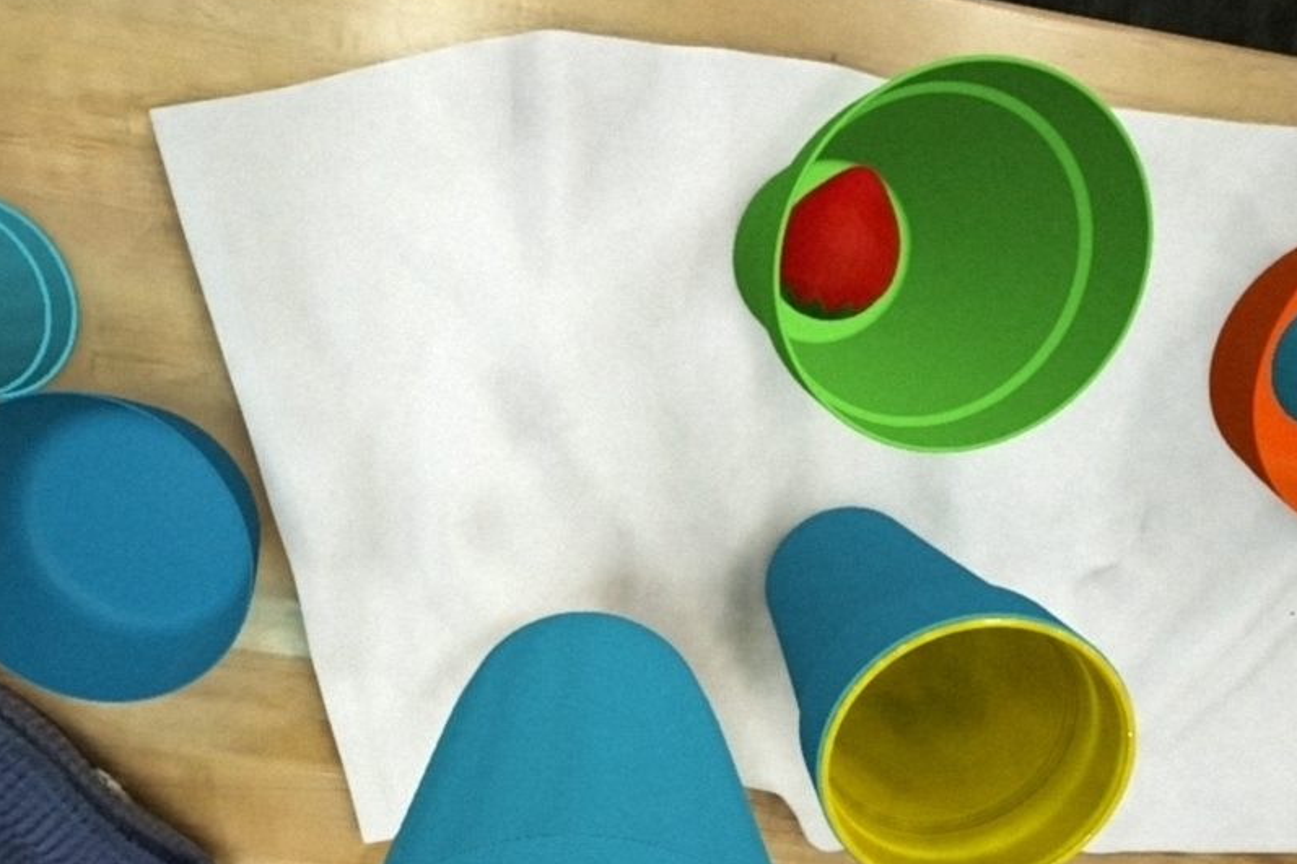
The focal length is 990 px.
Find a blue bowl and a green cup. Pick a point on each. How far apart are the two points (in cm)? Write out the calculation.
Blue bowl: at (52, 516), depth ≈ 40.0 cm
Green cup: at (1040, 225), depth ≈ 27.2 cm
Difference across the image ≈ 34.9 cm
Depth difference = 40.0 − 27.2 = 12.8 cm
Distance = √(difference across the image² + depth difference²) = √(34.9² + 12.8²) = 37.2 cm
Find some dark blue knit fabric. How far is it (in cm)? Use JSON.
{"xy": [43, 822], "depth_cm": 40.4}
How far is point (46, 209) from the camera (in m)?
0.366
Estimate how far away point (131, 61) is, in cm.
35.0
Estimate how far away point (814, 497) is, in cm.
40.1
